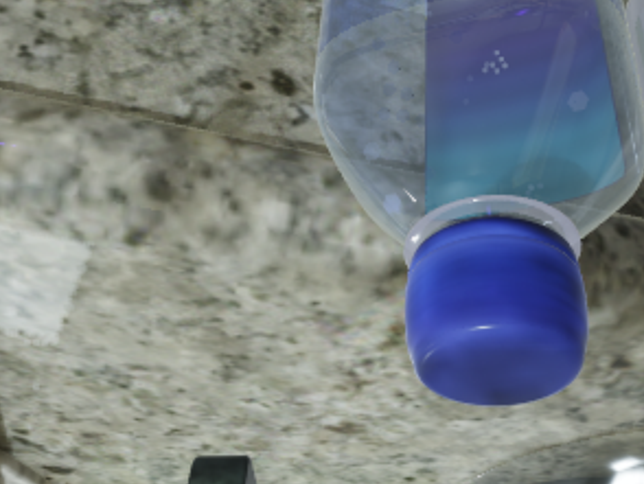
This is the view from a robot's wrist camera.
distant one of the water bottle at (533, 38), the point at (360, 314)	The point at (360, 314).
the point at (7, 364) compared to the point at (485, 371), nearer	The point at (485, 371).
nearer to lens (the point at (152, 474) / the point at (248, 12))	The point at (248, 12).
the point at (171, 206) distance from viewpoint	224 mm.
